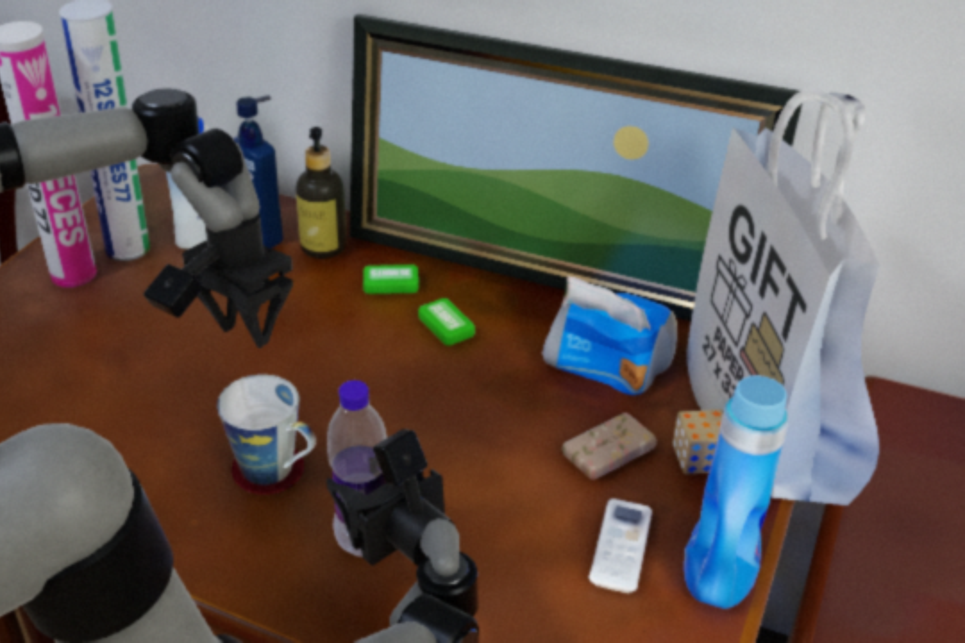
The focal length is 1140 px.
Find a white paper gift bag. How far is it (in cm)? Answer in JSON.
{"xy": [788, 265], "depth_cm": 119.5}
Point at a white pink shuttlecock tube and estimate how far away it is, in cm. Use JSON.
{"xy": [59, 204], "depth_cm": 159.1}
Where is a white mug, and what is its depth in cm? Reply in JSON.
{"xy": [267, 450], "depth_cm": 129.8}
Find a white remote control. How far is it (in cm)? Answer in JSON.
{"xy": [631, 520], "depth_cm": 128.2}
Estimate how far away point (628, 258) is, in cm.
158.2
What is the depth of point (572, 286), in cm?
147.1
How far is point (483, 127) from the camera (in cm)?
158.6
